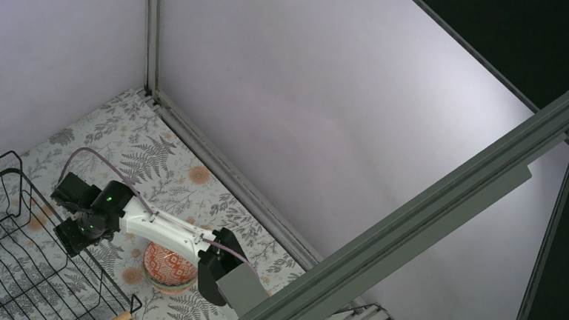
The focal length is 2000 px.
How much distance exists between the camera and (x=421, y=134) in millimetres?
3625

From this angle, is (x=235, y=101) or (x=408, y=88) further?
(x=235, y=101)

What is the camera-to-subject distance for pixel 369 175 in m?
3.868

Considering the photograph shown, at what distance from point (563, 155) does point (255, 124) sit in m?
1.012

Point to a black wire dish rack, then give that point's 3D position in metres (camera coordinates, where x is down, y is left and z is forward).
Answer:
(125,314), at (0.297, 0.305, 3.841)

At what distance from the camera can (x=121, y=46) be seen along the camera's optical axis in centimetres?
424.1

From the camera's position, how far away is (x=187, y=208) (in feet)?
13.859

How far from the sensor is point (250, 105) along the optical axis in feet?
13.539

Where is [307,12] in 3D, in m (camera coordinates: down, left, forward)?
(-0.276, -0.042, 3.732)

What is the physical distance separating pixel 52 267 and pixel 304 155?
56.6cm

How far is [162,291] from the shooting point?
13.290 feet

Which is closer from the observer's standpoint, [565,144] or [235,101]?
[565,144]

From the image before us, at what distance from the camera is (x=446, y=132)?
3553 millimetres

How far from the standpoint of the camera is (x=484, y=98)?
3393 millimetres

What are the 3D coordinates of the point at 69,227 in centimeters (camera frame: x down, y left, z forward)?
(12.9, 41.3, 384.1)

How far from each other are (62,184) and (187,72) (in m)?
0.644

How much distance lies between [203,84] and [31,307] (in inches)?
23.87

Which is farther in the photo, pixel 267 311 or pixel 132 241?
pixel 132 241
